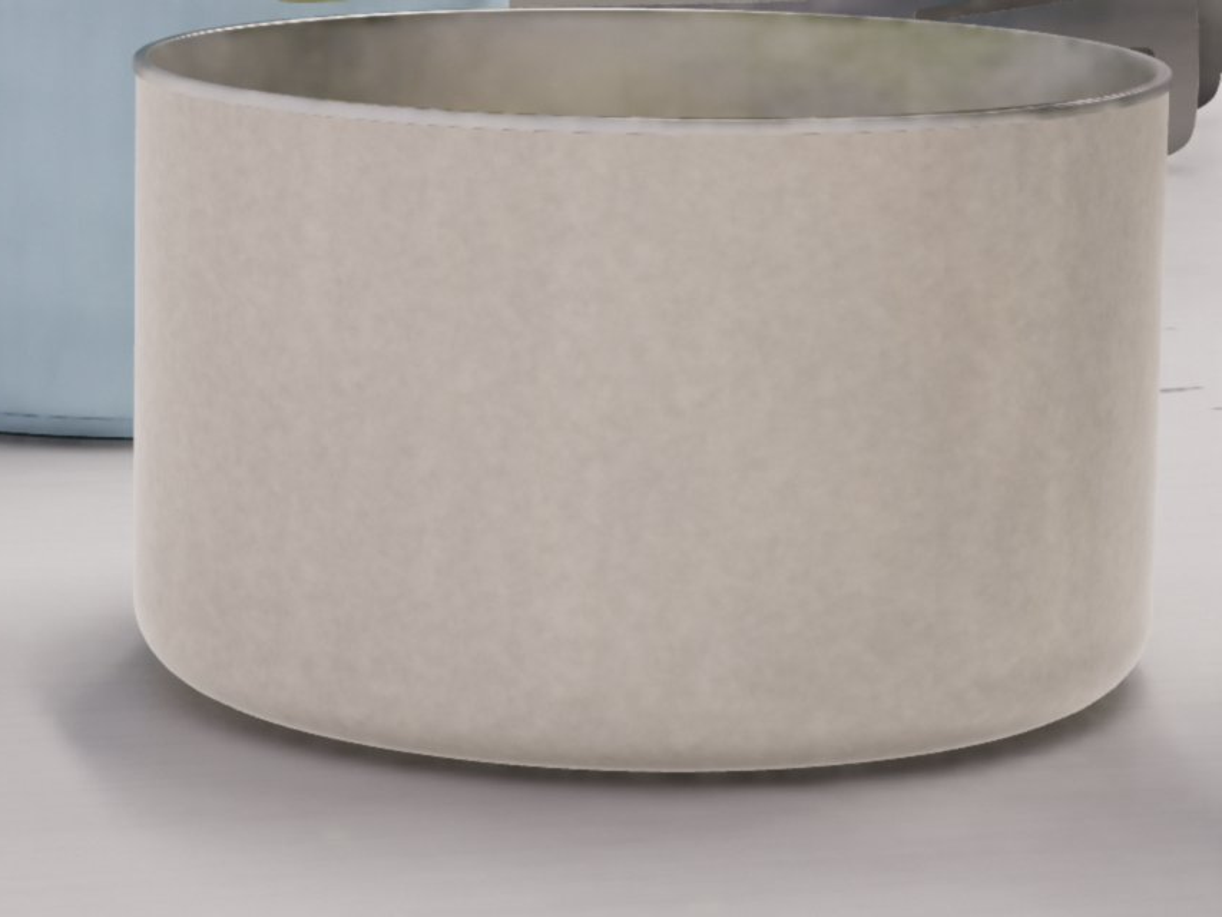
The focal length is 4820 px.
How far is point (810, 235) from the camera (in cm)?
48.1
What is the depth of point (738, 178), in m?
0.478
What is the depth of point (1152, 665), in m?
0.546
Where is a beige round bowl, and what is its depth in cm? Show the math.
Position in the image: (768, 330)
Opposite edges: (134, 378), (1158, 400)
Span in the image = √((1158 - 134)² + (400 - 378)²) = 1024 px
Real span ≈ 10.9 cm
Distance = focal length · real span / span in the image = 4820 · 10.9 / 1024 = 51.3 cm
